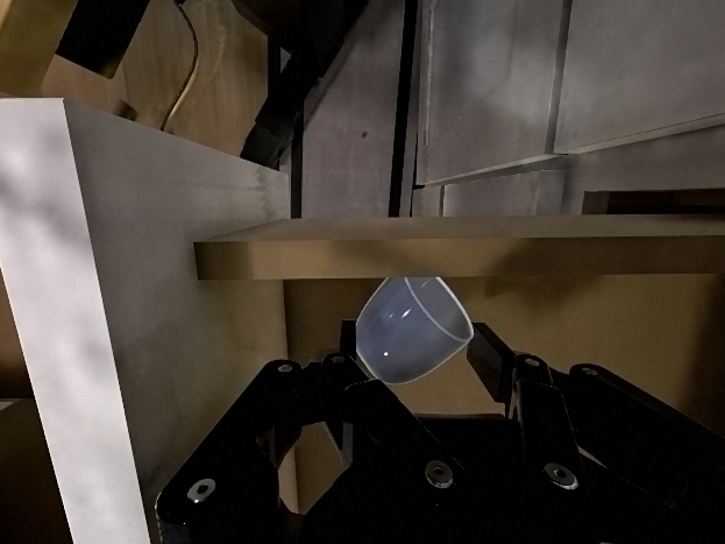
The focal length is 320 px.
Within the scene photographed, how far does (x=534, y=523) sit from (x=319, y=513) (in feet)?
0.138

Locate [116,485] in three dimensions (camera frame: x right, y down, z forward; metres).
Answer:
(-0.056, 0.048, 0.072)

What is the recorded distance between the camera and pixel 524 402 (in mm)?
89

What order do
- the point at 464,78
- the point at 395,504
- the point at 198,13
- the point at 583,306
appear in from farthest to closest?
1. the point at 198,13
2. the point at 464,78
3. the point at 583,306
4. the point at 395,504

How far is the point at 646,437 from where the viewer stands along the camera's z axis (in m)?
0.093

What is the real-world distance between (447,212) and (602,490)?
450mm

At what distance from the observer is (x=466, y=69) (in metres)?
0.424

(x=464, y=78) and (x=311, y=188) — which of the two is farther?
(x=311, y=188)

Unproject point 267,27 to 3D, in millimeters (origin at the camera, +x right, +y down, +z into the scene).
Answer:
(-206, -526, 675)

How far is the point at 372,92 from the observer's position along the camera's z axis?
824mm

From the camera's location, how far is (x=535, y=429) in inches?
3.12

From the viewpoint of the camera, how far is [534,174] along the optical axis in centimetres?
24.8

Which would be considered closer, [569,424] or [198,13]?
[569,424]

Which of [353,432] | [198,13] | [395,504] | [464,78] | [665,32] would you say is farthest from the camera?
[198,13]

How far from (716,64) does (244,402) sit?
0.702ft

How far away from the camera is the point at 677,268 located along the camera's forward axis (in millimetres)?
100

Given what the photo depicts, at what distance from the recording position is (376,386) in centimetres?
9.4

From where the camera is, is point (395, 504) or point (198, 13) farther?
point (198, 13)

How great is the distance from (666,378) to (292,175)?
0.833 meters

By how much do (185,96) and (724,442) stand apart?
3.489 ft

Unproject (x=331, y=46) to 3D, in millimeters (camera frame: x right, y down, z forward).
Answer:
(-68, -486, 676)

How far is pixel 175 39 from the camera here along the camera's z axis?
79.9 centimetres

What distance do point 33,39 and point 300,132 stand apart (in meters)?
0.708
